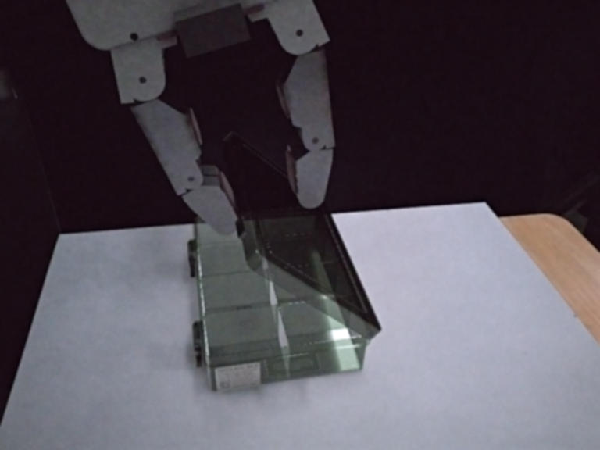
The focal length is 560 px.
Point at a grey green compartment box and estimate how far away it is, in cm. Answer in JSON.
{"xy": [329, 327], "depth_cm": 49.3}
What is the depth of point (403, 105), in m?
1.526
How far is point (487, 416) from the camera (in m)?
0.428
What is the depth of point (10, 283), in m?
0.793
